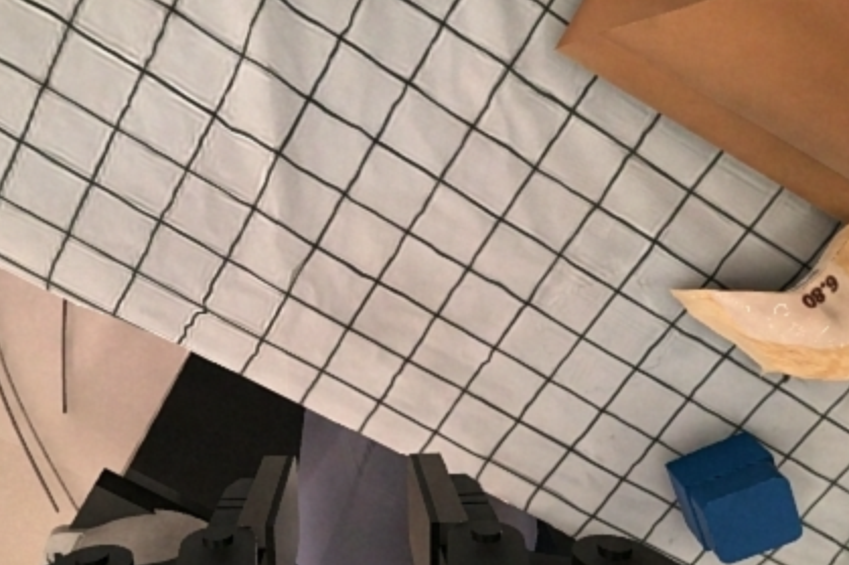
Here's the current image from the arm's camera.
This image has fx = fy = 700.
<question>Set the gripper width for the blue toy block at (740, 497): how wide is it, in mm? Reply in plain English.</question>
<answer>The blue toy block at (740, 497) has a width of 80 mm.</answer>
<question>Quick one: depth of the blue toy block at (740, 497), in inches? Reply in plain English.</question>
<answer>The blue toy block at (740, 497) has a depth from the camera of 18.4 in.</answer>
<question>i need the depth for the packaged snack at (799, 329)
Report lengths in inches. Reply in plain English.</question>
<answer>Along the camera's viewing axis, the packaged snack at (799, 329) is 17.0 in out.</answer>
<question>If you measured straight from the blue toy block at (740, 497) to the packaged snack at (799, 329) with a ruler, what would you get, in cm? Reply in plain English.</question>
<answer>The blue toy block at (740, 497) and the packaged snack at (799, 329) are 11.8 cm apart.</answer>
